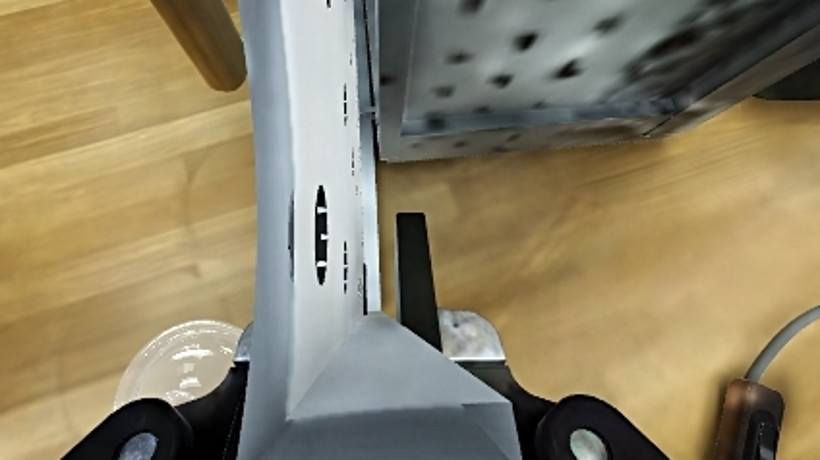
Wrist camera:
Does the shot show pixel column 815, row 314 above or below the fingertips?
below
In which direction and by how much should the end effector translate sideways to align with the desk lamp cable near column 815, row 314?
right: 264 millimeters
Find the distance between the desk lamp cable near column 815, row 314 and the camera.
about 222 millimeters
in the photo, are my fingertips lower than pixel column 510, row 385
no
